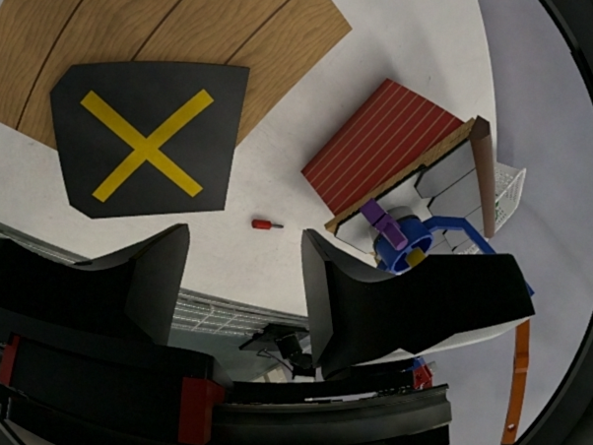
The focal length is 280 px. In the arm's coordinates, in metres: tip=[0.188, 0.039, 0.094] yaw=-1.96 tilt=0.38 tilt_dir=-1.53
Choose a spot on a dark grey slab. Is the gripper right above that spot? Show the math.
Dark grey slab: pixel (165, 141)
Where the gripper would land: (211, 151)
Offset right in the image: about -0.031 m
Offset up in the image: about 0.015 m
Image right, in the arm's axes = (cos(yaw), sin(yaw)) = (cos(-1.96), sin(-1.96)) = (-0.379, -0.925)
Image up, in the arm's axes = (-sin(yaw), cos(yaw)) = (0.925, -0.379)
Move = offset right * image right + offset up * image up = -0.031 * (-0.379, -0.925) + 0.015 * (0.925, -0.379) = (0.026, 0.023) m
Target = tip + move = (0.188, 0.039) + (0.026, 0.023) = (0.214, 0.062) m
Length of the move = sqrt(0.026^2 + 0.023^2) = 0.035 m
Lined up (within 0.02 m)? 0.035 >= 0.02, so no
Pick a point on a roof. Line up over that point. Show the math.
Roof: pixel (355, 171)
Where the gripper would land: (211, 151)
Offset right in the image: about 0.168 m
Offset up in the image: about -0.073 m
Image right, in the arm's axes = (cos(yaw), sin(yaw)) = (cos(-1.96), sin(-1.96)) = (-0.379, -0.925)
Image up, in the arm's axes = (-sin(yaw), cos(yaw)) = (0.925, -0.379)
Move = offset right * image right + offset up * image up = 0.168 * (-0.379, -0.925) + (-0.073) * (0.925, -0.379) = (-0.131, -0.128) m
Target = tip + move = (0.188, 0.039) + (-0.131, -0.128) = (0.057, -0.089) m
Length of the move = sqrt((-0.131)^2 + (-0.128)^2) = 0.183 m
Lined up before moving (within 0.02 m)? 0.183 >= 0.02, so no
